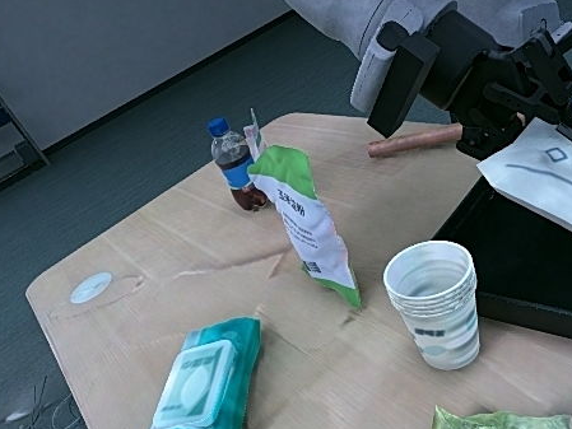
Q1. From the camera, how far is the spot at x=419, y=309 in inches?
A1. Somewhere near 15.0 in.

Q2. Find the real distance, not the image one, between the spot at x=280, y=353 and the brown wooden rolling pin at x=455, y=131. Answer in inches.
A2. roughly 17.6 in

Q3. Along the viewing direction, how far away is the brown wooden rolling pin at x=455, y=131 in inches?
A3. Around 29.9 in.

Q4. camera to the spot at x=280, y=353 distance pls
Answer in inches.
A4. Approximately 20.9 in.

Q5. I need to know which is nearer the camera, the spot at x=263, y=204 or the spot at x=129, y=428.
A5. The closer one is the spot at x=129, y=428.

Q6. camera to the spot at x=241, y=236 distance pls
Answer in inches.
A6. The spot at x=241, y=236 sits about 31.2 in away.

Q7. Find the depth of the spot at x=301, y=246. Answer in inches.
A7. Roughly 21.9 in from the viewpoint.

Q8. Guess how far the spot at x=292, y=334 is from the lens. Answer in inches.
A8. 21.6 in, roughly.

